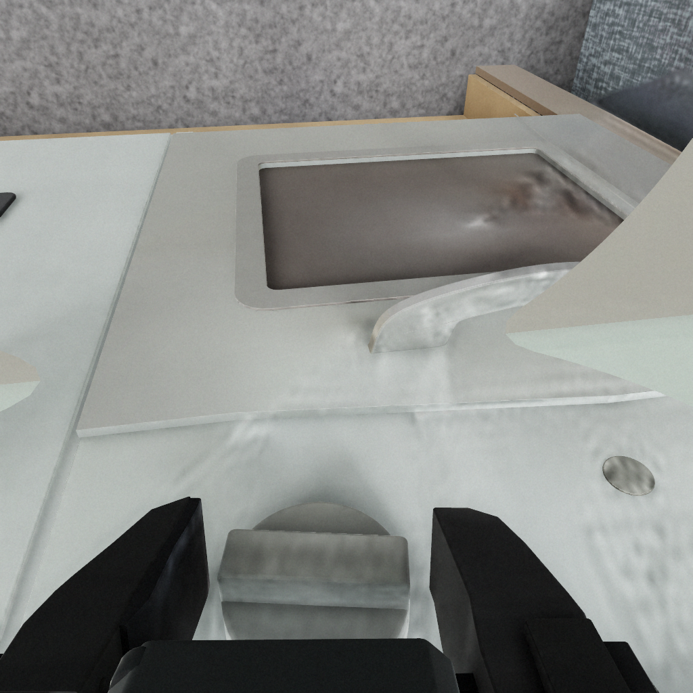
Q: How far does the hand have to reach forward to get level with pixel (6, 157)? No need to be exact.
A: About 0.29 metres along the axis.
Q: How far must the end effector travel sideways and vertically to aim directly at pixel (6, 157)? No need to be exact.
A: Shift it 0.23 metres to the left and 0.10 metres up.
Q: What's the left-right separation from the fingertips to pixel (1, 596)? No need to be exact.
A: Just about 0.08 metres to the left.
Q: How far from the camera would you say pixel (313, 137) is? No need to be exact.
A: It's roughly 0.38 metres from the lens.
